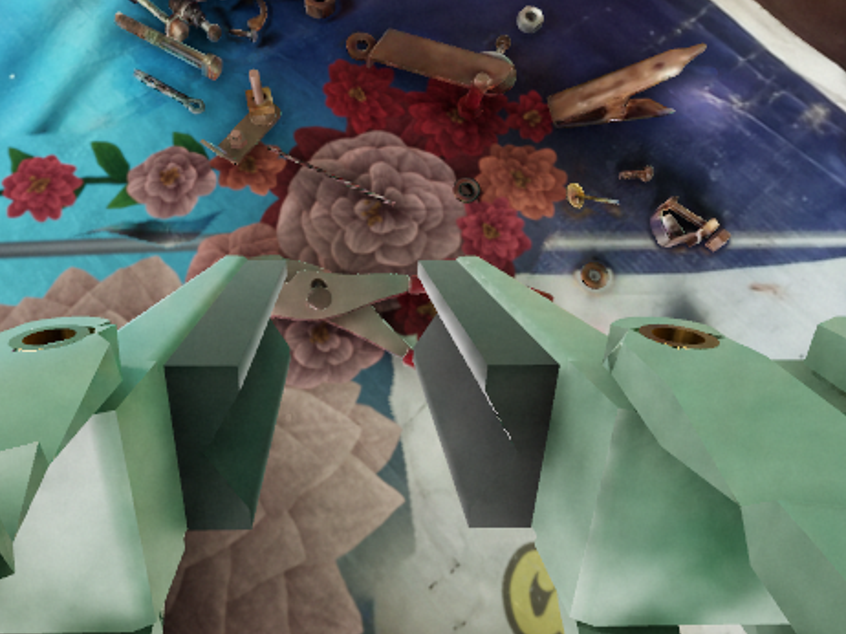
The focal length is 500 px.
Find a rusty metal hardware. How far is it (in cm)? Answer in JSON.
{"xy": [667, 228], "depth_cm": 26.7}
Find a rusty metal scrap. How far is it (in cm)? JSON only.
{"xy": [603, 107], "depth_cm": 27.5}
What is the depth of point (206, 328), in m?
0.061
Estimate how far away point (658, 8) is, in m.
0.308
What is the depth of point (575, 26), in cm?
30.2
